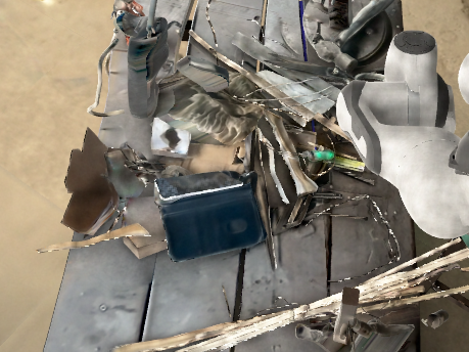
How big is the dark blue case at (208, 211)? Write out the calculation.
Actual size ≈ 18.0 cm
Edges: (162, 221), (256, 201)
Size in the image = √((256 - 162)² + (221 - 201)²) = 96 px
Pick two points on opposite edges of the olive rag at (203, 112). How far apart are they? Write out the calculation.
Actual size ≈ 19.9 cm
Edges: (158, 94), (250, 132)
Size in the image = √((250 - 158)² + (132 - 94)²) = 100 px
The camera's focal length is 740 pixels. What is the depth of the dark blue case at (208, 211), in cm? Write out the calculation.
Distance = focal length × actual size / size in the image = 740 × 18.0 / 96 = 138.8 cm
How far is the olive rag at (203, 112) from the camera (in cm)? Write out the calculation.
Distance = focal length × actual size / size in the image = 740 × 19.9 / 100 = 147.3 cm
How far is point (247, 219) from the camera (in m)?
1.332
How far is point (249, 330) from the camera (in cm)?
120.6
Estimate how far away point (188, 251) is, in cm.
127.8
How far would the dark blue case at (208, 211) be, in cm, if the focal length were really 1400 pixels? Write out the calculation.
Distance = focal length × actual size / size in the image = 1400 × 18.0 / 96 = 262.5 cm
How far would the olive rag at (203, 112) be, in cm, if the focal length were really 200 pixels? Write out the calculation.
Distance = focal length × actual size / size in the image = 200 × 19.9 / 100 = 39.8 cm
